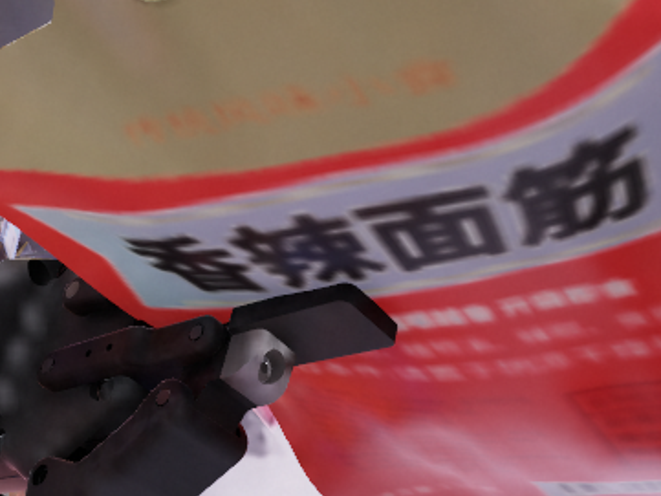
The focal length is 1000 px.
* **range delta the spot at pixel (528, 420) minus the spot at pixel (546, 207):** 6.5 centimetres.
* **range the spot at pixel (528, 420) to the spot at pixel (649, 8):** 13.0 centimetres.
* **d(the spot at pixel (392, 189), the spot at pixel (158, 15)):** 5.8 centimetres.
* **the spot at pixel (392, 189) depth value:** 20.3 centimetres.
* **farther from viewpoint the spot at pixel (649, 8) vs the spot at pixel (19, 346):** The spot at pixel (19, 346).
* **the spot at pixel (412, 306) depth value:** 23.8 centimetres.
